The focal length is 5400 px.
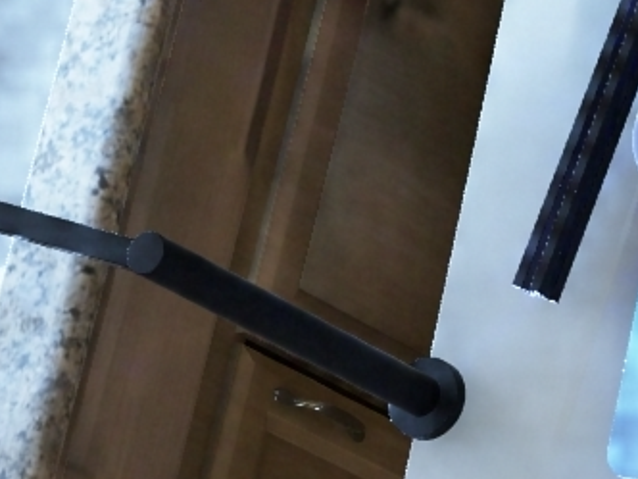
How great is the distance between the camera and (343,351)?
3787mm

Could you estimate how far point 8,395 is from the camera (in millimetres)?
4149

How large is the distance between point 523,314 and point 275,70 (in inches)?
20.67

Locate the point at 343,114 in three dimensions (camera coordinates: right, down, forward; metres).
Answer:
(0.020, -0.102, 4.422)

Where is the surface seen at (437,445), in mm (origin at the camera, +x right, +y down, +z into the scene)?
(85, 148, 3888)

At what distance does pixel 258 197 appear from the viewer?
171.29 inches

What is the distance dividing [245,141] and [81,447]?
30.0 cm

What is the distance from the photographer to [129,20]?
4.20 meters

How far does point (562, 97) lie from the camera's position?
3921 mm

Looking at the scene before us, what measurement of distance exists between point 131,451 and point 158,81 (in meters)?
0.29

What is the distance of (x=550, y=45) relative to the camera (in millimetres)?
3943

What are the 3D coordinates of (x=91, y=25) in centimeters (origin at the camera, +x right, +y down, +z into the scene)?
(-17.8, -16.7, 422.1)

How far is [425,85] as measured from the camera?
4.51 m

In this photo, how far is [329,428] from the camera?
14.479ft

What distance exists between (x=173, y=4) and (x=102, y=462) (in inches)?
14.17

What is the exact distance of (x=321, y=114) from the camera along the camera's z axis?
4.38m
